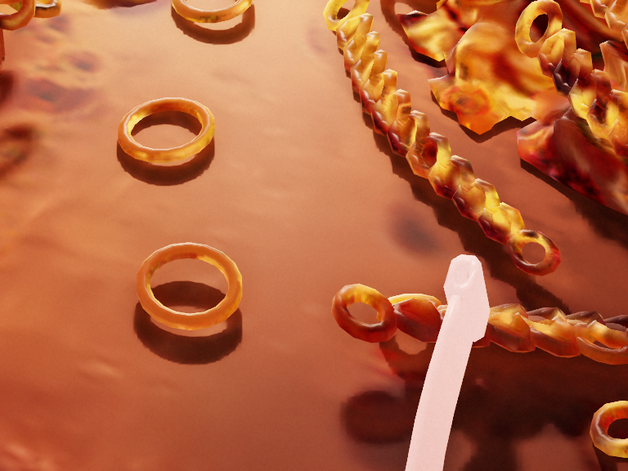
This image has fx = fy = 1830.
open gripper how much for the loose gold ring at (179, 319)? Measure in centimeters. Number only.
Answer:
2.8
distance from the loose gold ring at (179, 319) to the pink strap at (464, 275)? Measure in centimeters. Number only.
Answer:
7.7
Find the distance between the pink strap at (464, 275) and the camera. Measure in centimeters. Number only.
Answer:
47.2
